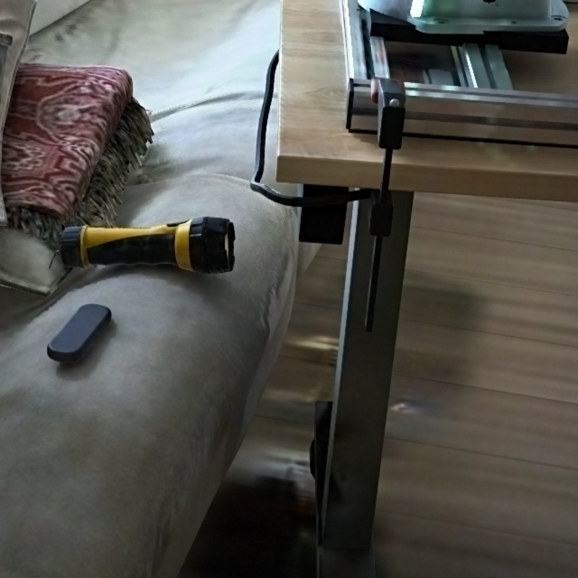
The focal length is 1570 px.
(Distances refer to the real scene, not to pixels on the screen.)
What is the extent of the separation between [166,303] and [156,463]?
0.26 metres

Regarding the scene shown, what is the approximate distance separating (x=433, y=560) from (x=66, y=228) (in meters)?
0.69

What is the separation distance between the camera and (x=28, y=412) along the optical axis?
161.0cm

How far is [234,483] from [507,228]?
3.461ft

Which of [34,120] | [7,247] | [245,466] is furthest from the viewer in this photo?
[245,466]

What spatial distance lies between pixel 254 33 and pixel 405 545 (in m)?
1.01

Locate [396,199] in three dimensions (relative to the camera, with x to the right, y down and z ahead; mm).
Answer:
(119, -99, 1734)

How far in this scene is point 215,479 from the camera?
5.769 ft

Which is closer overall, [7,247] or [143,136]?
[7,247]

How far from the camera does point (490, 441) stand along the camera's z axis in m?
2.41

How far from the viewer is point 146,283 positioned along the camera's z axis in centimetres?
182.2

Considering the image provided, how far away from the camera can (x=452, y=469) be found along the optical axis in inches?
91.89

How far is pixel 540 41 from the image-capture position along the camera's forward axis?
161.4cm

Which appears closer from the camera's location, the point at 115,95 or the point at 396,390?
the point at 115,95

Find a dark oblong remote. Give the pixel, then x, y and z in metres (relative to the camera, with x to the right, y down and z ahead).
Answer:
(69, 349), at (-0.231, 0.064, 1.655)

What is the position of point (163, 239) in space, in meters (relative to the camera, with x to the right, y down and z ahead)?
(-0.146, -0.058, 1.839)

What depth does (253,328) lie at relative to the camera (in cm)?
187.3

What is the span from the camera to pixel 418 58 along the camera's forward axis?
5.540 feet
